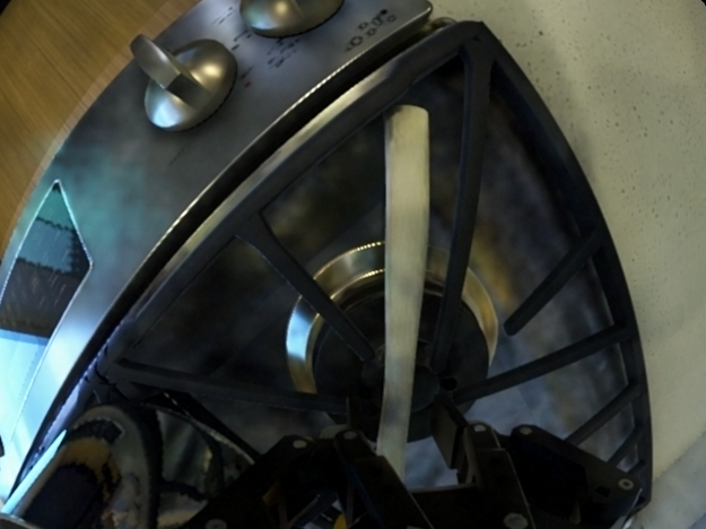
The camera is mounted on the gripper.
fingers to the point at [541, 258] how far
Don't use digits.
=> thirteen centimetres
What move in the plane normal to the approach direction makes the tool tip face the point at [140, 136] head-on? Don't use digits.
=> fourteen centimetres left, fifteen centimetres up
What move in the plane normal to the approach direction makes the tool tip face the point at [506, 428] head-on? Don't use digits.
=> thirteen centimetres right, seven centimetres down
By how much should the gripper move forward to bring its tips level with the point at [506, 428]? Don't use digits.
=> ten centimetres
